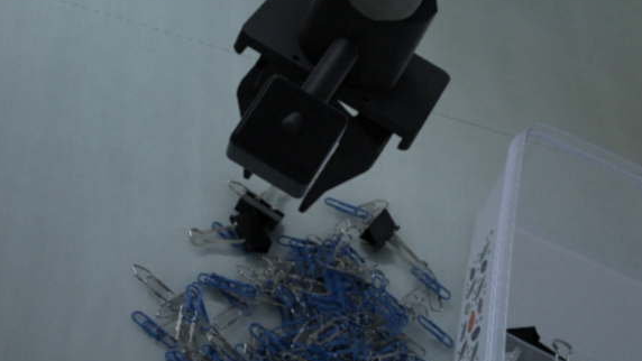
### Which one is farther, camera-wise: the spot at column 290, row 99 or the spot at column 33, row 52? Reply in plain English.
The spot at column 33, row 52 sits farther back.

### Tell me the distance from the viewpoint to the black binder clip at column 268, row 218. Reply in plain English.
77 cm, roughly.

### From the camera, how far is the spot at column 46, row 175? Reply in plain English.
About 74 cm from the camera.

### Camera-to-spot at column 411, row 8 range? Reply in plain English.
Looks like 66 cm.

